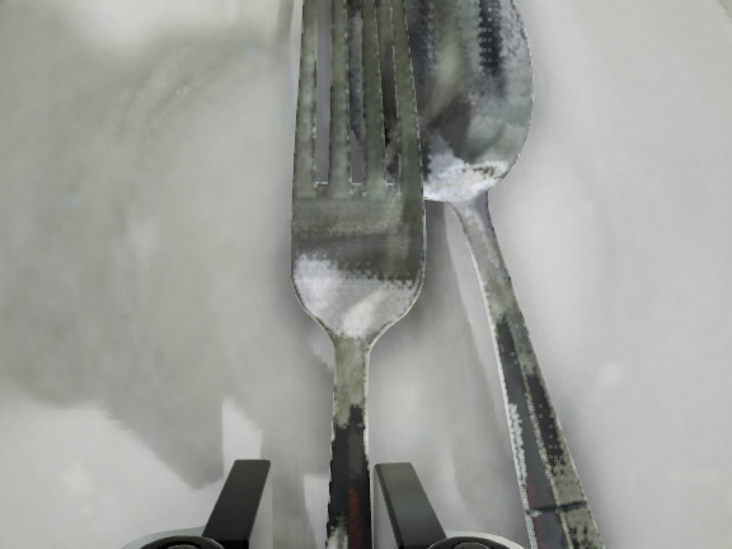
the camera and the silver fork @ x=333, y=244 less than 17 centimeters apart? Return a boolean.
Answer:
True
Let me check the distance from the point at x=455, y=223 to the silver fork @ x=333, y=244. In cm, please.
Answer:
2.7 centimeters
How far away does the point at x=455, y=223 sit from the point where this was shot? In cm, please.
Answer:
13.3 centimeters
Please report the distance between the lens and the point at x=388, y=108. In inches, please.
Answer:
5.1 inches
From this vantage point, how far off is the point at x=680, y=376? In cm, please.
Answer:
12.8 centimeters
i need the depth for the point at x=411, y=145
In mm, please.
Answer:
122 millimeters
